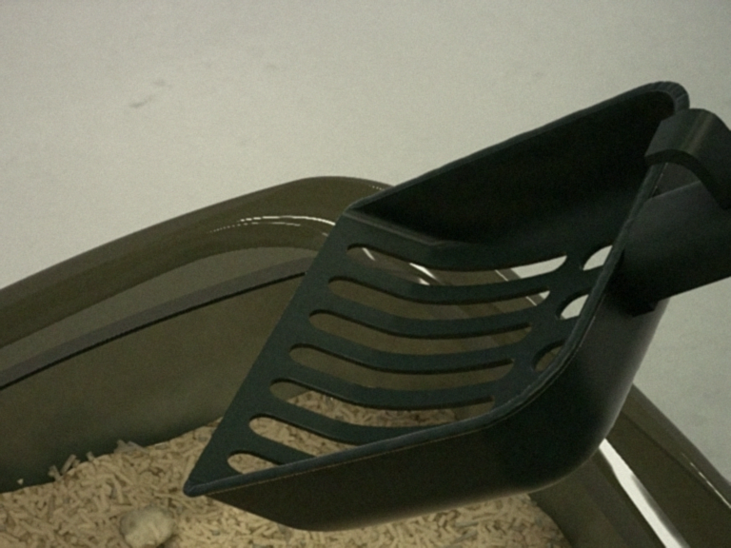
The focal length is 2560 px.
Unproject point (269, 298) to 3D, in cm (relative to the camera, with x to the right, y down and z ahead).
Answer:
(-2.7, 0.7, 72.3)

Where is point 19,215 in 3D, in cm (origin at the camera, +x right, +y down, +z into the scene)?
(-11.5, -1.9, 85.0)

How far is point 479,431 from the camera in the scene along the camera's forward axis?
0.499m

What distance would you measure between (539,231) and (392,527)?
0.477ft

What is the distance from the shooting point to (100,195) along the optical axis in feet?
2.804

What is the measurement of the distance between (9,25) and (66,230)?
0.384 feet

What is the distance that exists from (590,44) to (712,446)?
195mm

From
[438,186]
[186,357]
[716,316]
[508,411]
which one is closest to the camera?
[508,411]

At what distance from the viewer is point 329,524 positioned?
54.8 cm

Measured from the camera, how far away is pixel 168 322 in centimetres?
71.4

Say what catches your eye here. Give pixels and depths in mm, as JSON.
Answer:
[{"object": "black slotted litter scoop", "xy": [653, 194], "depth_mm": 522}]

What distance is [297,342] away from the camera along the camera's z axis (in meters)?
0.591

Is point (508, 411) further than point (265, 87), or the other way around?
point (265, 87)

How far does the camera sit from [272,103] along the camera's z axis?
0.884 metres

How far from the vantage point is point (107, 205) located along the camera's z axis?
850 millimetres

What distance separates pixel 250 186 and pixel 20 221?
7.7cm

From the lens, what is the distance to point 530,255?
59.5 cm

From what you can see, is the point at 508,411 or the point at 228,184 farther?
the point at 228,184
